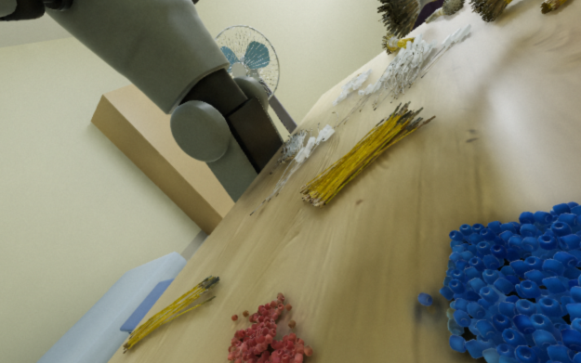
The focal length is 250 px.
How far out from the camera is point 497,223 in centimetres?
10.5

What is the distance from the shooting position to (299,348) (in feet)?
0.408

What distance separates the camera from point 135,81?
0.582m

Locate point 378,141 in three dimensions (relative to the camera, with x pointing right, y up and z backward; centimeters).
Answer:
(8.3, 3.8, -23.9)

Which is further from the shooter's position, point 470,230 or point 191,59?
point 191,59

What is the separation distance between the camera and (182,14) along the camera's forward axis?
550 mm

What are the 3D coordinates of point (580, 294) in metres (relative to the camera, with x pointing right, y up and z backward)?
(0.083, -0.032, -0.073)

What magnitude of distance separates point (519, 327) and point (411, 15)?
0.289m

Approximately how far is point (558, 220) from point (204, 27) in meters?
0.704

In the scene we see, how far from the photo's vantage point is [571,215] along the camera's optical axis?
90mm

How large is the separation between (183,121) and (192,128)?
25 millimetres

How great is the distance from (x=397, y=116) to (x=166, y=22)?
52.1 centimetres

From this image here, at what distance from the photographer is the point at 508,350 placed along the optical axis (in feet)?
0.250

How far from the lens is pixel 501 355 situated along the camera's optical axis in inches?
3.00

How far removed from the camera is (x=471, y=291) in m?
0.095

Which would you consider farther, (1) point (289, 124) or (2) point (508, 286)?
(1) point (289, 124)

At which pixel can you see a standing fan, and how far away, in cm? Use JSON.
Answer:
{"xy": [251, 61], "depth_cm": 138.4}
